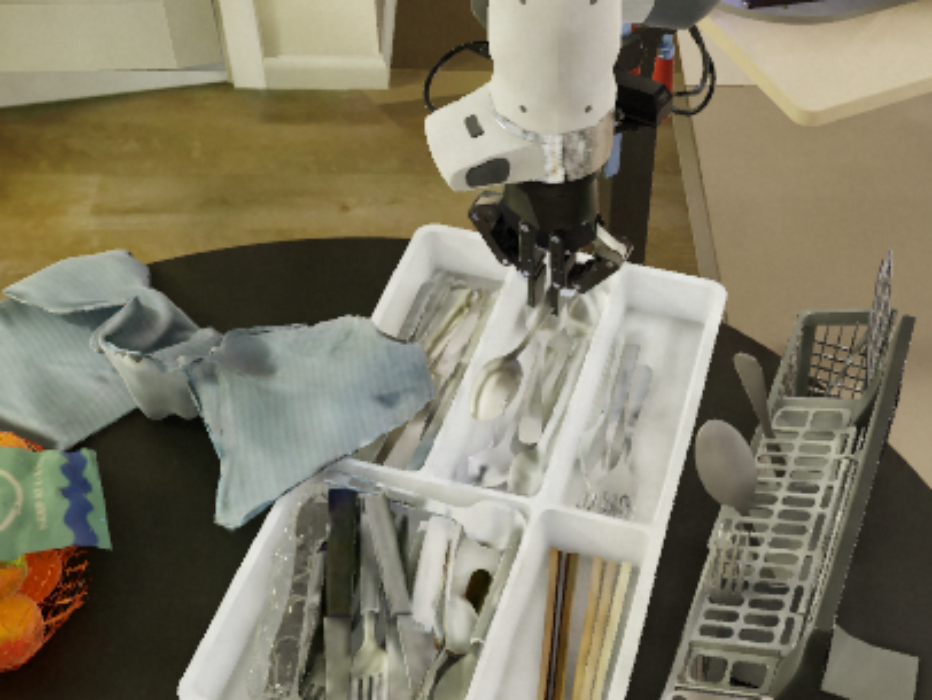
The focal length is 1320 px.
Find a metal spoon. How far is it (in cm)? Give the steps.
Location: (717, 471)
Opposite edges: (726, 422), (726, 504)
Size in pixels = 504 - 422 = 82 px
Real size ≈ 5.6 cm
Depth = focal length × real size / size in pixels = 1320 × 5.6 / 82 = 90.1 cm
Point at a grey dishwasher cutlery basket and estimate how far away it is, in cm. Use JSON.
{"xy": [820, 494], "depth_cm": 89.9}
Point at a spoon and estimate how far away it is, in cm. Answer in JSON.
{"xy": [501, 379], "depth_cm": 101.6}
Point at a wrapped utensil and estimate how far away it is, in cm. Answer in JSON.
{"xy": [297, 554], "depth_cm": 97.0}
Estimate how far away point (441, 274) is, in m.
1.222
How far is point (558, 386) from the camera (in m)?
1.143
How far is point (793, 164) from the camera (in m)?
2.559
